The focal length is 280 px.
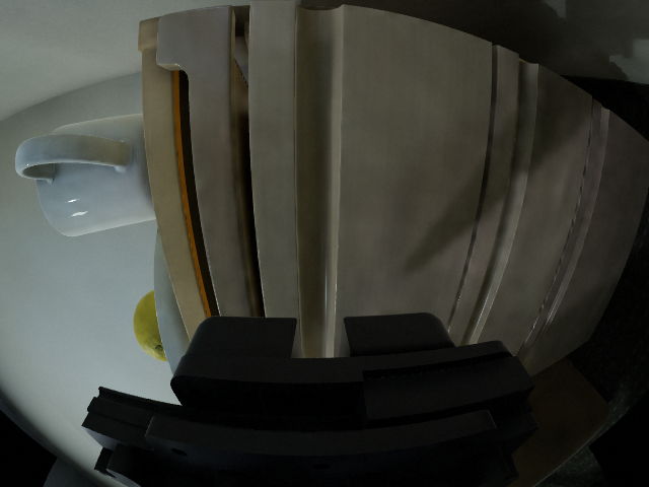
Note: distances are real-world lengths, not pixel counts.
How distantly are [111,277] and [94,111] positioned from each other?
0.514m

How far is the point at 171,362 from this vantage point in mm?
180

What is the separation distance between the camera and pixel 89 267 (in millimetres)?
698

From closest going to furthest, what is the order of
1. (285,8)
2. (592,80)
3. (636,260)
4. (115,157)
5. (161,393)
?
(285,8)
(115,157)
(592,80)
(636,260)
(161,393)

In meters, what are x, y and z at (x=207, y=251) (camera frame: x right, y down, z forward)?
(-0.062, 0.004, 0.140)

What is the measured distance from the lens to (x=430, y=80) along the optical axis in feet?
0.405

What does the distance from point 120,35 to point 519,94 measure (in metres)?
0.502

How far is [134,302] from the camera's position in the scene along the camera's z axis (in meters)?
0.784

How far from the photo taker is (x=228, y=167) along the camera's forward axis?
0.412 ft

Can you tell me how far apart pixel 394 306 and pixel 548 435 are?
443 millimetres

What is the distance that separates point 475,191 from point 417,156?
0.049m

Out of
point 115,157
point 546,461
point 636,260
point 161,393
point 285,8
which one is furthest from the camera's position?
point 161,393

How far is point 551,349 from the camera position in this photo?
0.304 metres

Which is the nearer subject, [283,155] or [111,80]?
[283,155]

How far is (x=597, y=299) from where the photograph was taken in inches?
11.71

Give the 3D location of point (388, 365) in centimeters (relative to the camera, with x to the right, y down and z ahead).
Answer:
(1.0, 1.9, 4.0)

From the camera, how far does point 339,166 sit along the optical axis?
0.135 metres

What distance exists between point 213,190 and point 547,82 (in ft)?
0.755

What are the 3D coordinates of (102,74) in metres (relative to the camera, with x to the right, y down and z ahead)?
(-0.526, -0.401, 0.440)

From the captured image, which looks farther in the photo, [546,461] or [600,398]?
[600,398]

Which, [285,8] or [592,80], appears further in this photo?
[592,80]

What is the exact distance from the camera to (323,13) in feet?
0.356

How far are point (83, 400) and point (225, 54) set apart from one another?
173.4 centimetres
